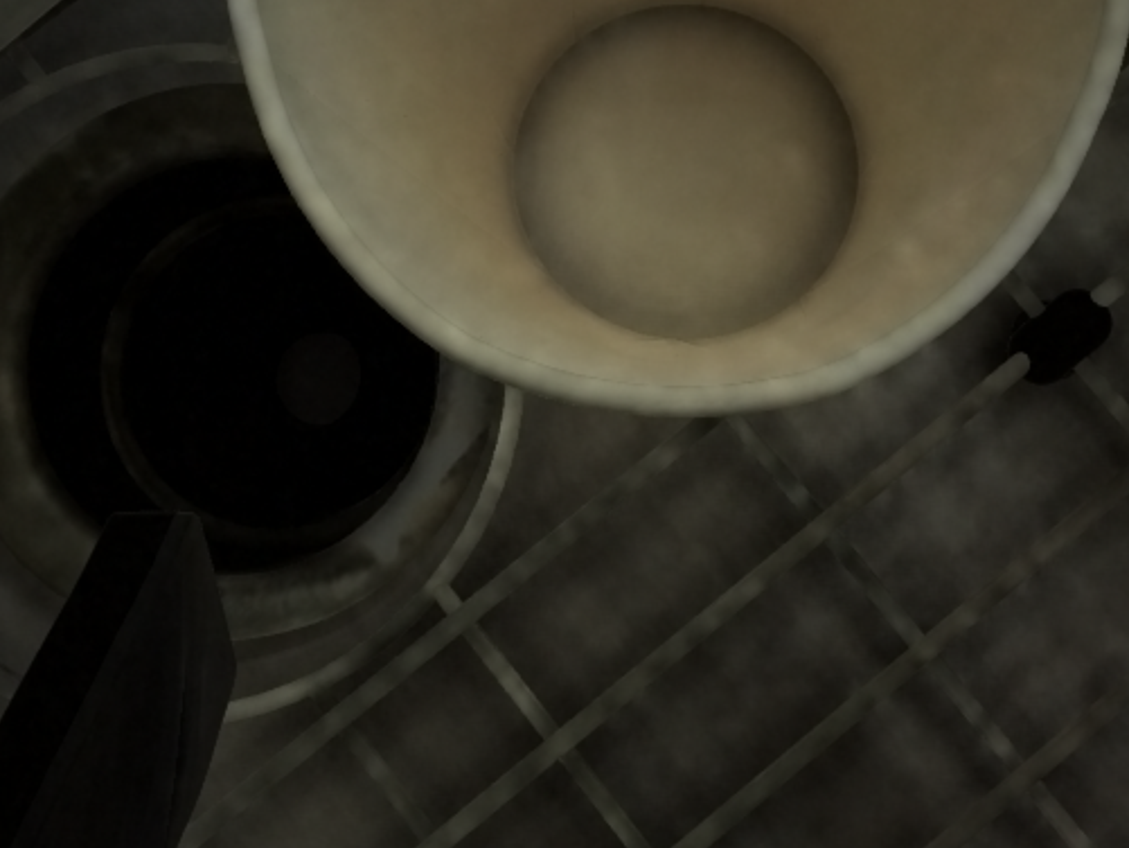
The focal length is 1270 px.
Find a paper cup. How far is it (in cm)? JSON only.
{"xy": [830, 46], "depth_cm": 21.3}
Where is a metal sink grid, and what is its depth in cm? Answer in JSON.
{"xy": [1060, 350], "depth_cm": 22.1}
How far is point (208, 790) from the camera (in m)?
0.25
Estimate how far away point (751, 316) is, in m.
0.22
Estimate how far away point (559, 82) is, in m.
0.22
